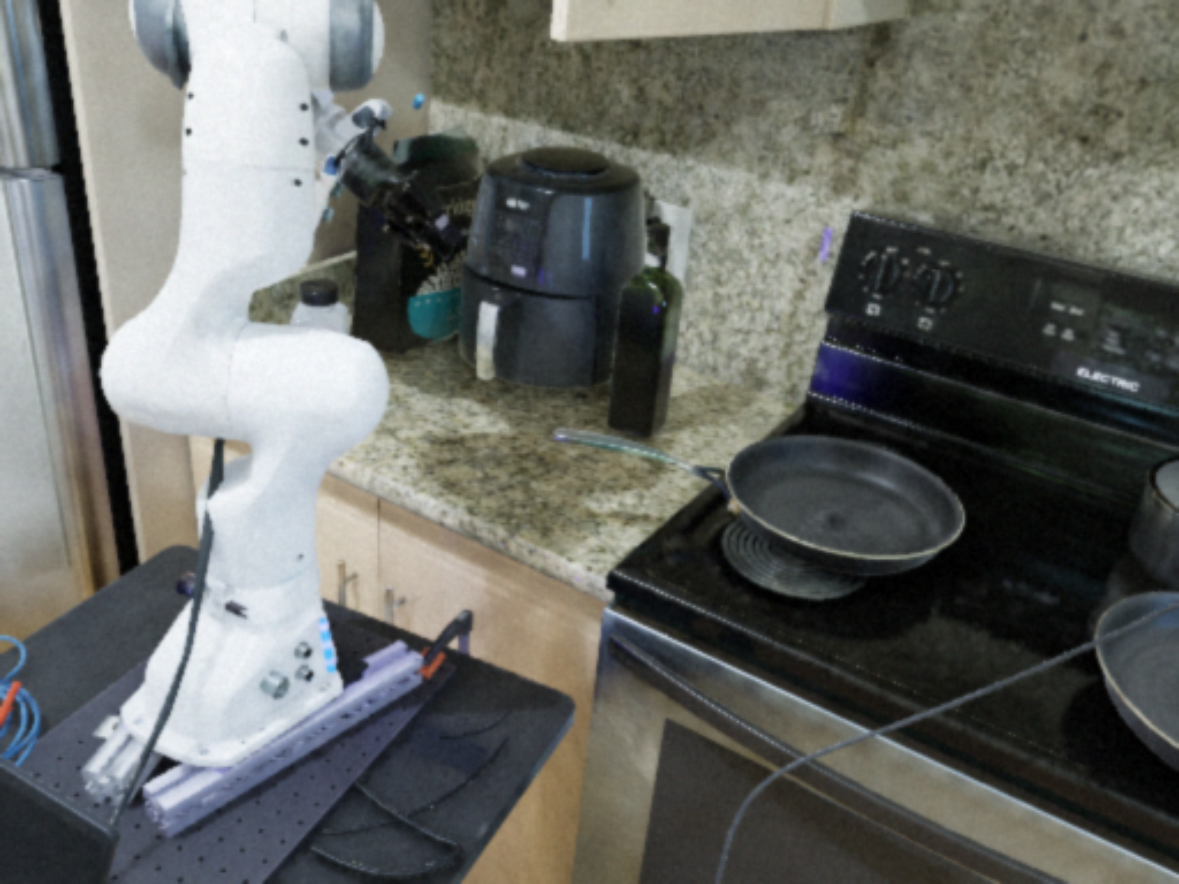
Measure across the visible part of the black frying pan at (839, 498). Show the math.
True size ≈ 48.6 cm
Edge pixels: (552, 433), (957, 534)
Size in pixels = sqrt((957 - 552)^2 + (534 - 433)^2) = 417 px
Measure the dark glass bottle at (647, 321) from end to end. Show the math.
True size ≈ 26.6 cm
Edge pixels: (632, 434), (656, 255)
Size in pixels = sqrt((656 - 632)^2 + (434 - 255)^2) = 181 px
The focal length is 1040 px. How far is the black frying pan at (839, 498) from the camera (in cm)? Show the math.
Depth = focal length * true size / size in pixels = 1040 * 48.6 / 417 = 121.2 cm
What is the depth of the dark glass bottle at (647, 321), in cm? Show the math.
Depth = focal length * true size / size in pixels = 1040 * 26.6 / 181 = 152.8 cm
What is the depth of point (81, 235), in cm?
140.9
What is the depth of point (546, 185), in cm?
150.0
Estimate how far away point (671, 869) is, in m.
1.247
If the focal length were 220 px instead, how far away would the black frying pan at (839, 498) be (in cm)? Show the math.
Depth = focal length * true size / size in pixels = 220 * 48.6 / 417 = 25.6 cm
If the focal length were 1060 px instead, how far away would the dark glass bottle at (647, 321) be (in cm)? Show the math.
Depth = focal length * true size / size in pixels = 1060 * 26.6 / 181 = 155.8 cm
